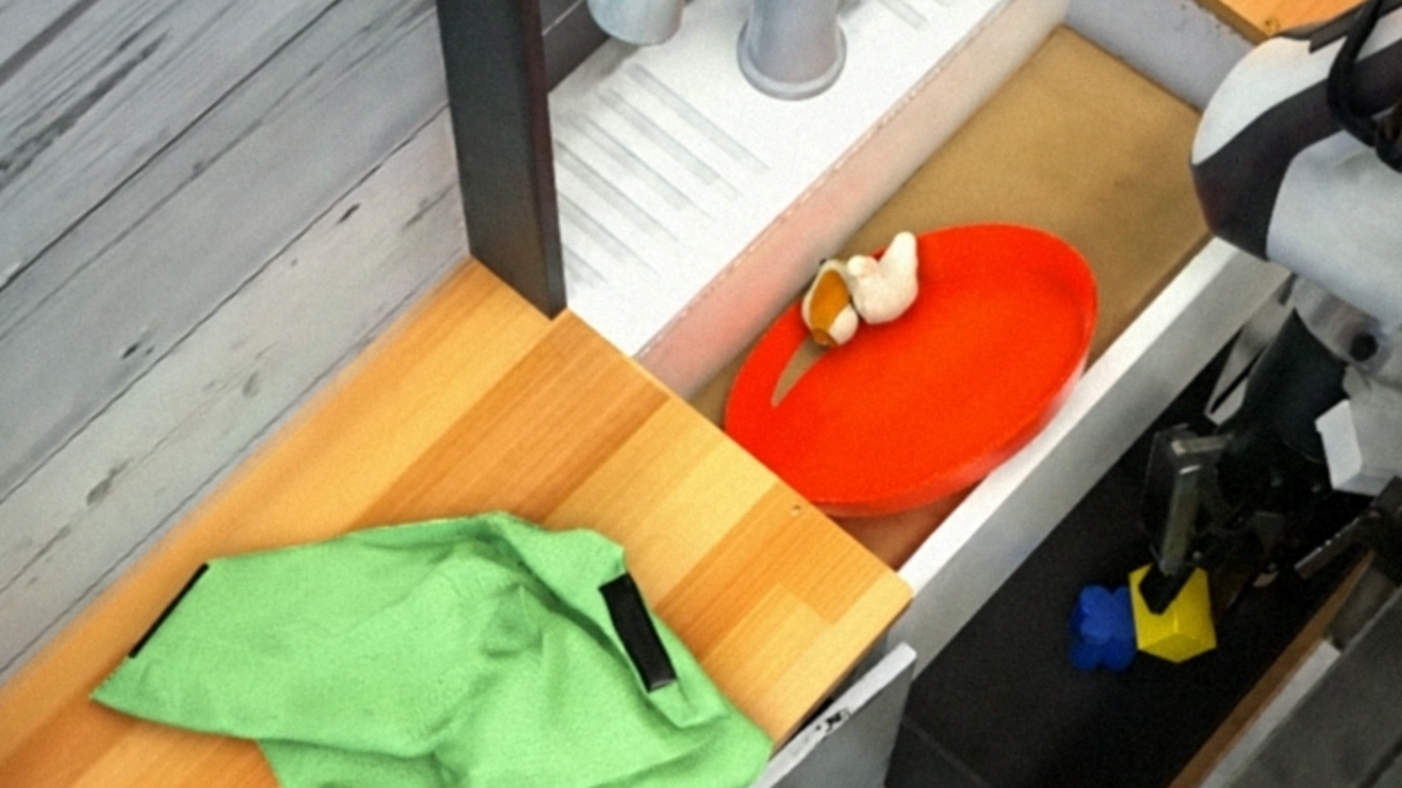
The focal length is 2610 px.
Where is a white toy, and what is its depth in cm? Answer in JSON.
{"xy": [833, 316], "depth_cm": 123.5}
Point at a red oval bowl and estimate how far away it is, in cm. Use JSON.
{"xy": [1005, 339], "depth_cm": 120.2}
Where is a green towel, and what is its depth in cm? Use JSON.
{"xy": [449, 760], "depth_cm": 103.7}
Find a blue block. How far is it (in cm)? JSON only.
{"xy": [1092, 618], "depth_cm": 145.1}
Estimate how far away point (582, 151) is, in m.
1.18
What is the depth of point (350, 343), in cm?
111.2
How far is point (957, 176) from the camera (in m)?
1.29
